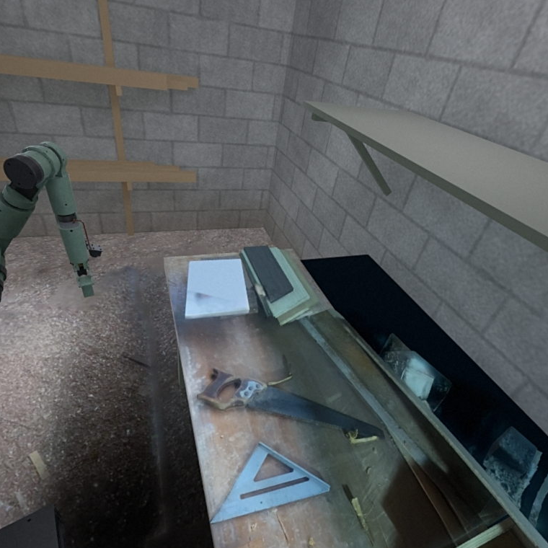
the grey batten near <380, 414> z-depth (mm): 883
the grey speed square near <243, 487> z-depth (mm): 702
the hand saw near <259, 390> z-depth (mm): 891
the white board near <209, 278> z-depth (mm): 1127
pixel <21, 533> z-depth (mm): 917
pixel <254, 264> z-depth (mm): 1312
